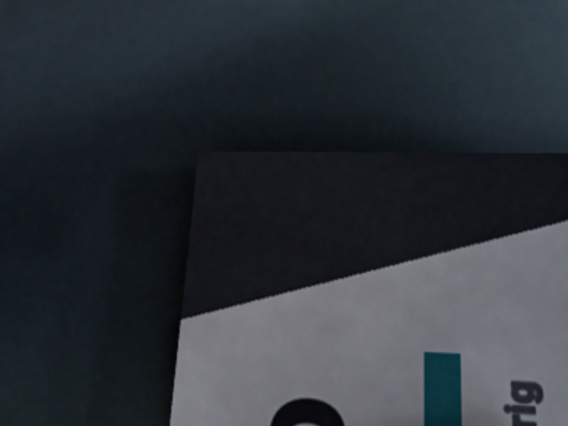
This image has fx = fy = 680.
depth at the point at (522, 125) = 0.15m
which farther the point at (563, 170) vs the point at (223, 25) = the point at (223, 25)
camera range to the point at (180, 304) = 0.15m
